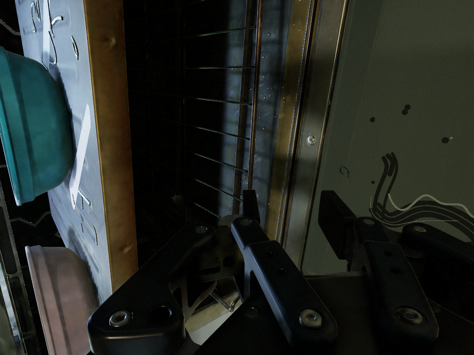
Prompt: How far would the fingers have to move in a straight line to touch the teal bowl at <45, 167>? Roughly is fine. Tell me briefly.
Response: About 6 inches.

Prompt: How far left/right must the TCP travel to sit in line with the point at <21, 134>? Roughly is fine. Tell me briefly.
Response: 6 inches left, roughly.

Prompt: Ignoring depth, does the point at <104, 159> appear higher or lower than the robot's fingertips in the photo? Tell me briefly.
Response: The point at <104, 159> is higher in the photo.

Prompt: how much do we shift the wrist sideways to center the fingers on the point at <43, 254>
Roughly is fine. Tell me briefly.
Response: Roughly 7 inches left for the point at <43, 254>.

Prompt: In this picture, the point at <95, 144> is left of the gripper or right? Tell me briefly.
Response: Left, as far as I can tell.

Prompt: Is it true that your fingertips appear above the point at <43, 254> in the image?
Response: Yes.

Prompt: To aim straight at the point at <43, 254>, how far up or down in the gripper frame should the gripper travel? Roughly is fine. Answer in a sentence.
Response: Nudge it 3 inches down.

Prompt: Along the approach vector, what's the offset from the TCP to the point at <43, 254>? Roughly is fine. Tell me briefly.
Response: Looks like 2 inches.

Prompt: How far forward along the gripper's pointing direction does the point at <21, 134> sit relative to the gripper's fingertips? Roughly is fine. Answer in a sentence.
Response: It's 1 inch.

